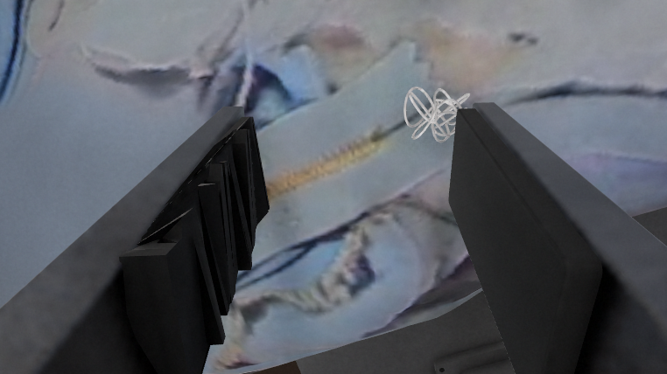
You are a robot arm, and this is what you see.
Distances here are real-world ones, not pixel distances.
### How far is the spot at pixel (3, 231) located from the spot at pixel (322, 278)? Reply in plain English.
They're about 101 millimetres apart.

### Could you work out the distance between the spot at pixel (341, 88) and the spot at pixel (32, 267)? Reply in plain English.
It's about 110 millimetres.

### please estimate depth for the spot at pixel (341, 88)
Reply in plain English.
About 122 millimetres.

